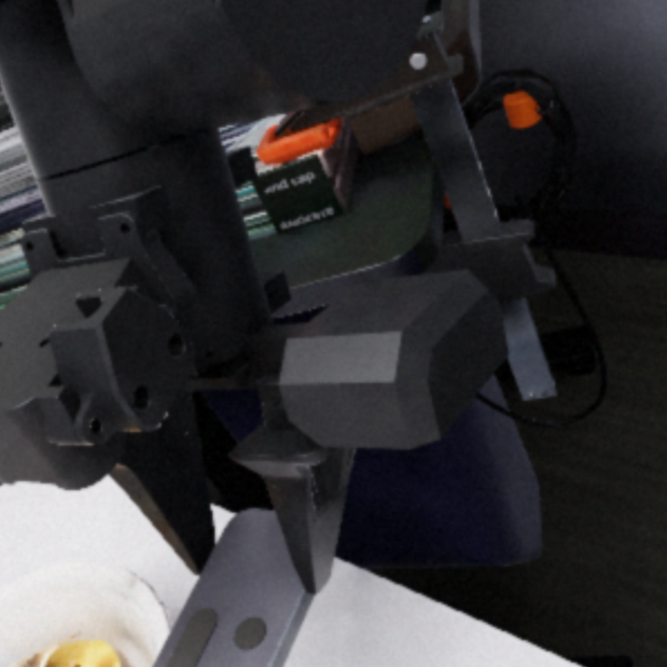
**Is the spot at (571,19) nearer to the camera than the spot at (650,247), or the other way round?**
the spot at (571,19)

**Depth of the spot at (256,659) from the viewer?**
approx. 0.28 metres

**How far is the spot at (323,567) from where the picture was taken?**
approx. 0.29 metres

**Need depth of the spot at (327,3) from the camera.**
approx. 0.18 metres

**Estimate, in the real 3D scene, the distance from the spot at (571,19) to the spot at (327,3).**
approx. 1.36 metres

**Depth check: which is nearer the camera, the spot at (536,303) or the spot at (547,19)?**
the spot at (547,19)

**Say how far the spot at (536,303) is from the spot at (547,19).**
approx. 0.50 metres

